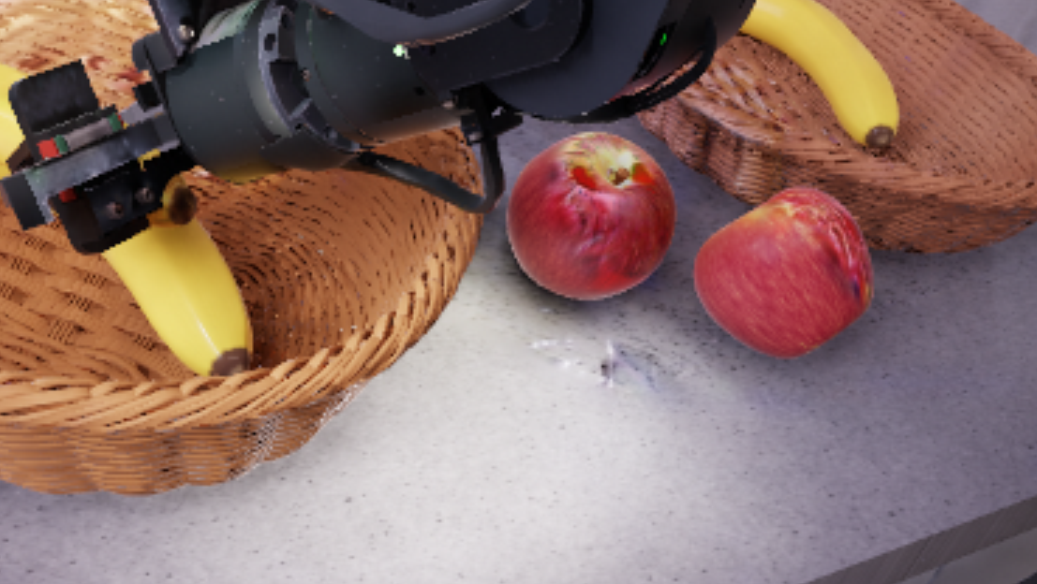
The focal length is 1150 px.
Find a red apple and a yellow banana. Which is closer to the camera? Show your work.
Red apple: at (785, 290), depth ≈ 48.7 cm
Yellow banana: at (872, 105), depth ≈ 69.1 cm
Depths: 48.7 < 69.1
Closer to the camera: red apple
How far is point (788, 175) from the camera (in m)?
0.584
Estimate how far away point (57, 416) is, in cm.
31.5
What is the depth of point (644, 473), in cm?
45.2
